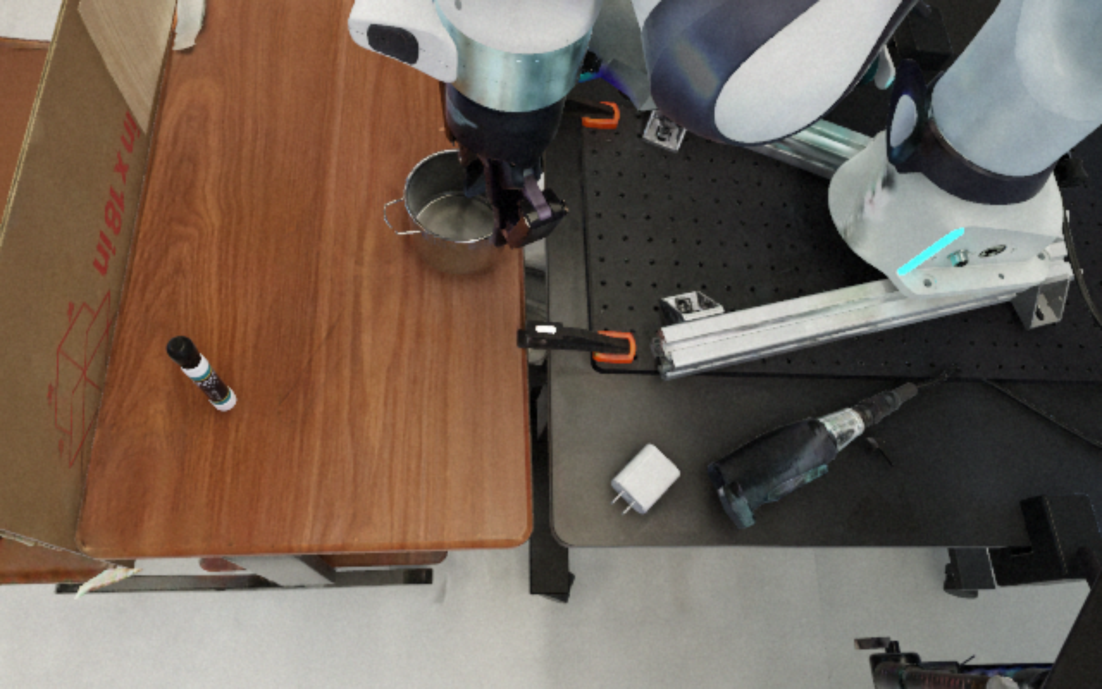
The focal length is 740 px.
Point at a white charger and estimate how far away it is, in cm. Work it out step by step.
Pixel: (646, 465)
Opposite edges: (625, 500), (666, 457)
Apparent size = √((666 − 625)² + (500 − 457)²) = 59 px
True size ≈ 5.2 cm
Distance = focal length × true size ÷ apparent size = 740 × 5.2 ÷ 59 = 65.2 cm
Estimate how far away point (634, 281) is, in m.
0.721
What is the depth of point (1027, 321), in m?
0.758
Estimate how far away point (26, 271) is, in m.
0.497
